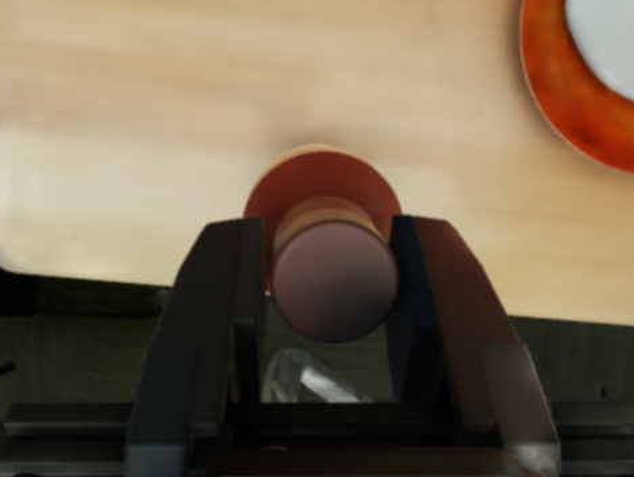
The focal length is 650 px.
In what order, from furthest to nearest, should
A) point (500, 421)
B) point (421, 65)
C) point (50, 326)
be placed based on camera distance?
point (50, 326) → point (421, 65) → point (500, 421)

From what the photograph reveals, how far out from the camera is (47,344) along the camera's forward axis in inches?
32.25

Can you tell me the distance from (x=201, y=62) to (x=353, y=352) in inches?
25.83

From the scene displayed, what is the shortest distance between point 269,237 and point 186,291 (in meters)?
0.031

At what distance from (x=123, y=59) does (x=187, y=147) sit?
3.6 cm

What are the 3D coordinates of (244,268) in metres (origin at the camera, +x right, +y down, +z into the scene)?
(-0.012, 0.005, 0.110)

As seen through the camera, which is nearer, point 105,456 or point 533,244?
point 105,456

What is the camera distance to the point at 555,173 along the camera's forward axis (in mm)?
226

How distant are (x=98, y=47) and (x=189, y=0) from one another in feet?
0.112

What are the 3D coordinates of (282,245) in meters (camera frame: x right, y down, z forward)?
(-0.006, 0.001, 0.107)

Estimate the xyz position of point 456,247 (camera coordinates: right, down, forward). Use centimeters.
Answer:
(2.5, 0.1, 11.6)

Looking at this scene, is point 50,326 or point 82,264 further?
point 50,326

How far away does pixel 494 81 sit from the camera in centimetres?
21.9

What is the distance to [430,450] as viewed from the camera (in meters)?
0.063

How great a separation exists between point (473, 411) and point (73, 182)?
0.568ft

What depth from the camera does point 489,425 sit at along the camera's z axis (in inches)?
3.55

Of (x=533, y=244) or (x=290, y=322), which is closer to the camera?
(x=290, y=322)

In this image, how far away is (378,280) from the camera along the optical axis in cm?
10.7

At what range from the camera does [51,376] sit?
82.8cm

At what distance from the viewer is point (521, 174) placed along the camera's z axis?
0.226 m

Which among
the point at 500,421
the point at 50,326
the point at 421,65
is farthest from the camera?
the point at 50,326

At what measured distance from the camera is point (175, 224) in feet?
0.741

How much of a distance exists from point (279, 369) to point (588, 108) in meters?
0.166
